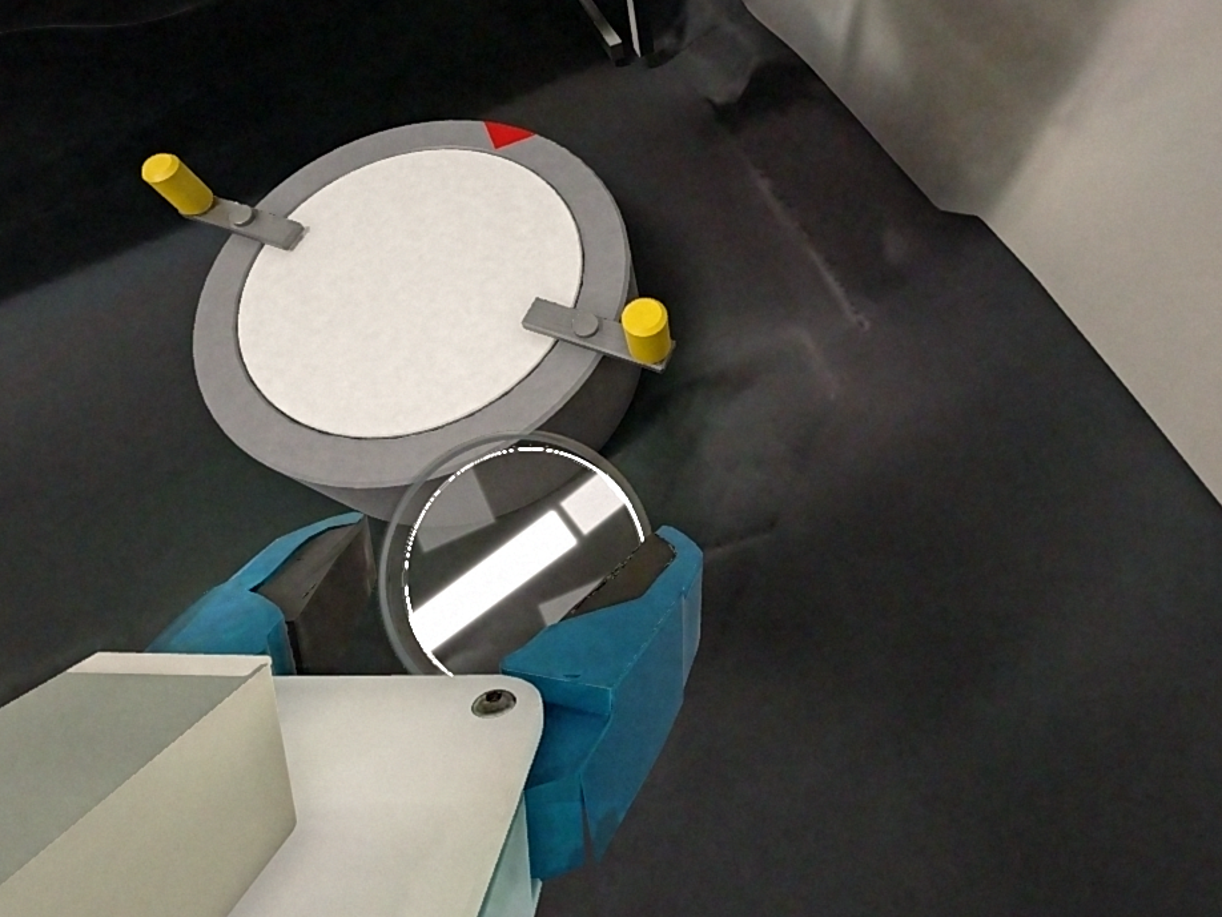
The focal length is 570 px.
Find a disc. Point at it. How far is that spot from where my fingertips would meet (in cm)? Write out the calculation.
Where the fingertips would meet: pixel (522, 548), depth ≈ 19.7 cm
Disc: pixel (407, 313), depth ≈ 26.8 cm
Forward = object depth − fingertip depth = 26.8 − 19.7 = 7.1 cm
Right of the fingertips ≈ -7.3 cm
Down from the fingertips ≈ -10.1 cm
Distance = √(forward² + right² + down²) = √(7.1² + (-7.3)² + (-10.1)²) = 14.3 cm
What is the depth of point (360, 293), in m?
0.27
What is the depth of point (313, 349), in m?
0.26
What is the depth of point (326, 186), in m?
0.30
